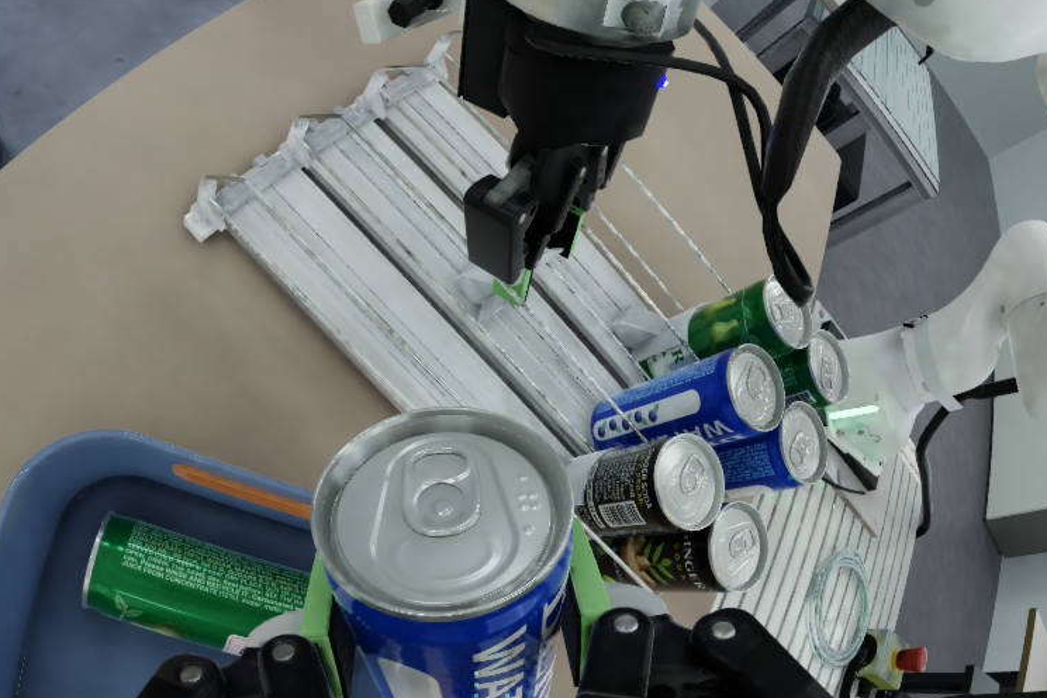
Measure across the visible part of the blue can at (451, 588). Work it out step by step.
Real span ≈ 4.5 cm
Edges: (330, 588), (565, 588)
Apparent span = 565 − 330 = 235 px
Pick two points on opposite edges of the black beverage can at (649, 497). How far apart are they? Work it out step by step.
Real span ≈ 5.0 cm
Edges: (641, 443), (655, 534)
Apparent span = √((655 − 641)² + (534 − 443)²) = 92 px
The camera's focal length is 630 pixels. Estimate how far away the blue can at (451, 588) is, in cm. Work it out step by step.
Distance = focal length × real span / apparent span = 630 × 4.5 / 235 = 12.1 cm
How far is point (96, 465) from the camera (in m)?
0.271
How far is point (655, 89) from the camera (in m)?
0.249
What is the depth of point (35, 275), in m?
0.314
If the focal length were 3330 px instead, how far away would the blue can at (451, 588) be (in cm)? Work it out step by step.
Distance = focal length × real span / apparent span = 3330 × 4.5 / 235 = 63.8 cm
